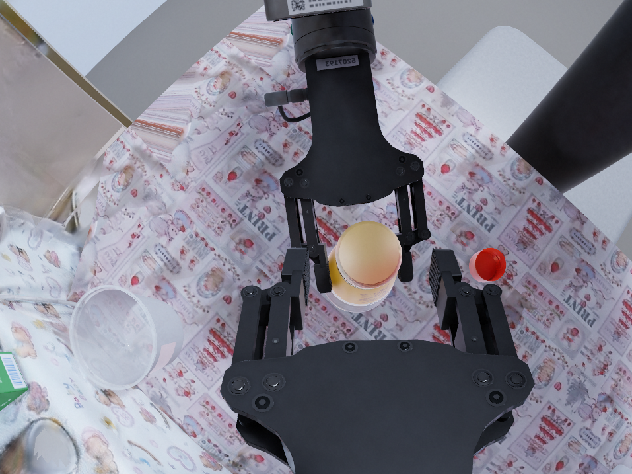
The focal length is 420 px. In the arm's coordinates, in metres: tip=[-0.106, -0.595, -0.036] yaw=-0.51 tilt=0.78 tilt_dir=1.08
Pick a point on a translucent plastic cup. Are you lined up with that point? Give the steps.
Translucent plastic cup: pixel (142, 339)
Spot straight below the gripper: (367, 267)
Gap right in the picture ≈ -0.258 m
Gap up in the picture ≈ -0.077 m
Picture right, in the arm's axes = (cos(yaw), sin(yaw)) = (cos(-0.51), sin(-0.51)) = (0.873, -0.488)
Picture up, in the arm's axes = (-sin(yaw), cos(yaw)) = (0.488, 0.873)
Move = gap right × picture right + gap up × picture up = -0.258 × (0.873, -0.488) + (-0.077) × (0.488, 0.873) = (-0.263, 0.059) m
Target = tip + move = (-0.106, -0.595) + (-0.263, 0.059) = (-0.369, -0.536) m
Distance to move = √((-0.263)² + 0.059²) = 0.270 m
Lined up (within 0.02 m)? 0.270 ≥ 0.02, so no
